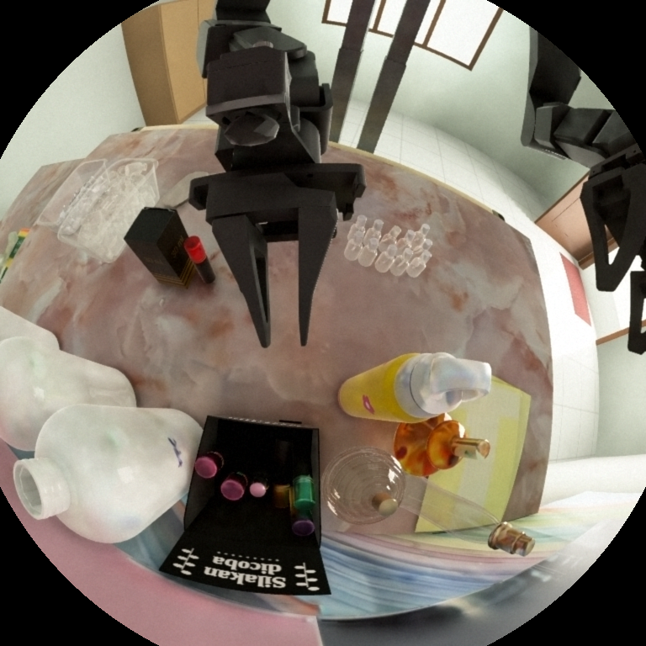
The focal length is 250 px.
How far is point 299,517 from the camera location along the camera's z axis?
0.163 metres

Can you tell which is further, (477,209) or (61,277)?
(477,209)

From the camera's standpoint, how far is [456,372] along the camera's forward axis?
97 millimetres

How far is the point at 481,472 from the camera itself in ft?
0.862

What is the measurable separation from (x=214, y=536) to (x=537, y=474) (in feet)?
1.664

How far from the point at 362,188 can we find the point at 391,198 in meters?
0.330

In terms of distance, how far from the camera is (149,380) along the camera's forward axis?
0.247 metres

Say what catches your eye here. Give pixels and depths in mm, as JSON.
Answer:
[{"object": "red-capped tube", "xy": [193, 248], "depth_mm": 225}, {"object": "ribbed clear perfume bottle", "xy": [349, 483], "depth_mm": 186}, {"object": "white bottle", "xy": [138, 473], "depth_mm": 96}, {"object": "pink-capped vial", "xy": [216, 456], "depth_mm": 181}, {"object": "green-capped tube", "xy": [307, 502], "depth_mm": 172}]

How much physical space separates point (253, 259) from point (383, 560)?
290mm

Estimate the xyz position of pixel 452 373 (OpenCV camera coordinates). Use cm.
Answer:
(5.7, 2.2, 9.8)

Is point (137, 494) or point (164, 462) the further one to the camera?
point (164, 462)

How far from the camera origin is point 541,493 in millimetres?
261

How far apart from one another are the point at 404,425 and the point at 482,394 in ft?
0.480

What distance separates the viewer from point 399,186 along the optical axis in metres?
0.418

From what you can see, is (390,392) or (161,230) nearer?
(390,392)

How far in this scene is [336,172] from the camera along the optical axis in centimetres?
11.7

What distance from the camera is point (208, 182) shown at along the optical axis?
11.3cm

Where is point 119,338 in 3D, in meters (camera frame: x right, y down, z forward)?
(-0.270, 0.021, 0.254)
